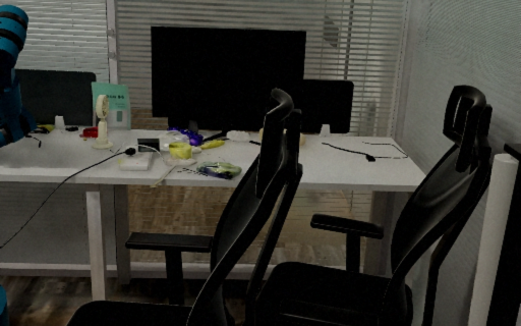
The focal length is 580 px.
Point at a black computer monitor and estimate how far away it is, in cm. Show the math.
Pixel: (196, 67)
Edge pixels: (151, 83), (303, 87)
Size in pixels = √((303 − 151)² + (87 − 83)²) = 152 px
Physical size ≈ 62.1 cm
Distance = focal length × physical size / size in pixels = 580 × 62.1 / 152 = 237.0 cm
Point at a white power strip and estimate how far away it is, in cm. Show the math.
Pixel: (127, 160)
Edge pixels: (122, 158), (150, 158)
Size in pixels = 150 − 122 = 28 px
Physical size ≈ 10.1 cm
Distance = focal length × physical size / size in pixels = 580 × 10.1 / 28 = 209.2 cm
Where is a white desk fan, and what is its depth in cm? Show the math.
Pixel: (100, 106)
Edge pixels: (102, 94), (102, 149)
Size in pixels = 149 − 94 = 55 px
Physical size ≈ 21.6 cm
Distance = focal length × physical size / size in pixels = 580 × 21.6 / 55 = 227.8 cm
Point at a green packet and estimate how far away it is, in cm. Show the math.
Pixel: (221, 170)
Edge pixels: (196, 168), (242, 171)
Size in pixels = √((242 − 196)² + (171 − 168)²) = 46 px
Physical size ≈ 16.6 cm
Distance = focal length × physical size / size in pixels = 580 × 16.6 / 46 = 209.3 cm
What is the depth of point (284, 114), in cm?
122.6
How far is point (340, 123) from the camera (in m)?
2.566
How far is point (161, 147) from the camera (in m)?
2.283
